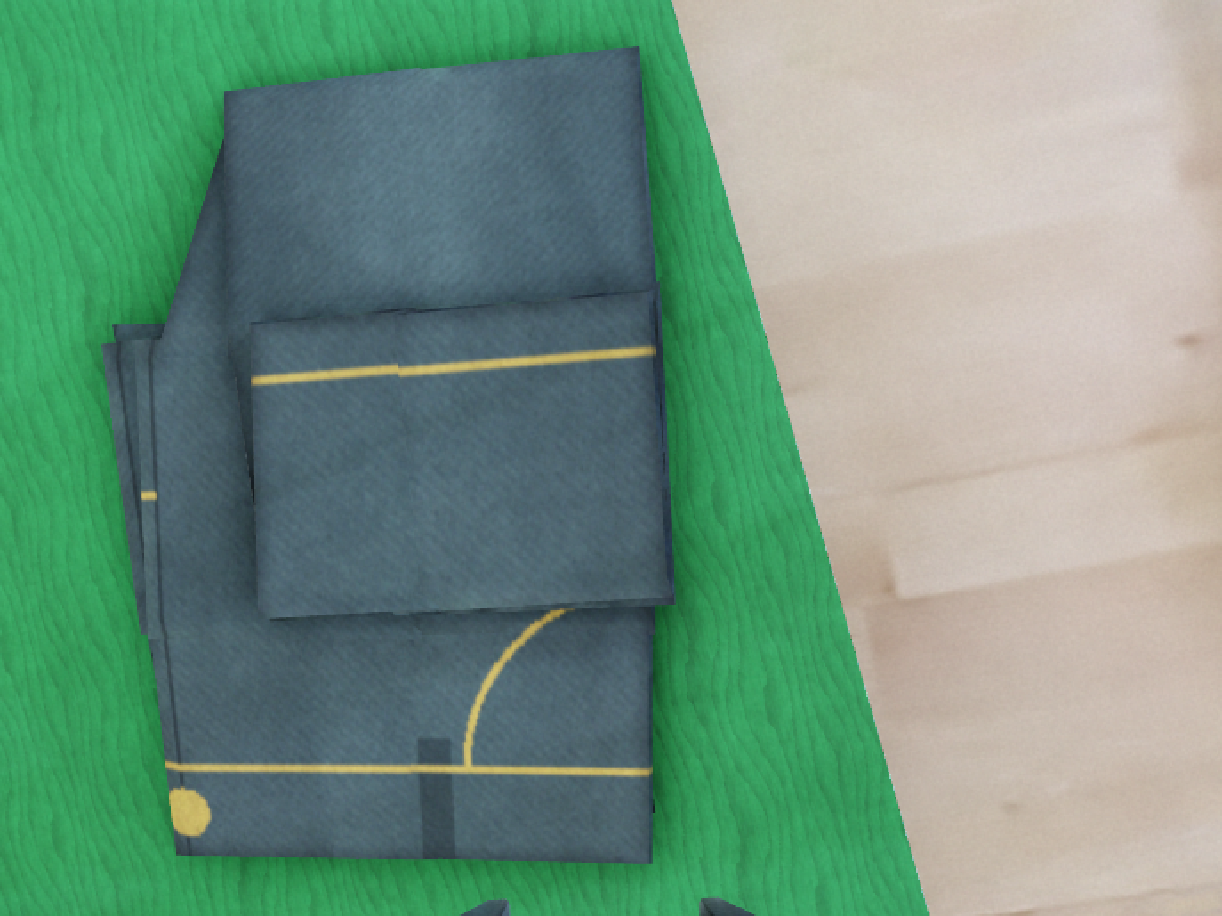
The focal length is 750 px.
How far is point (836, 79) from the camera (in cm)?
31.1
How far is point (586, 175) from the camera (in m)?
0.21
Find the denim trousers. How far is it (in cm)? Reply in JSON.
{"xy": [424, 324], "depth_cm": 20.2}
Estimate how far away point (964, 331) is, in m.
0.31
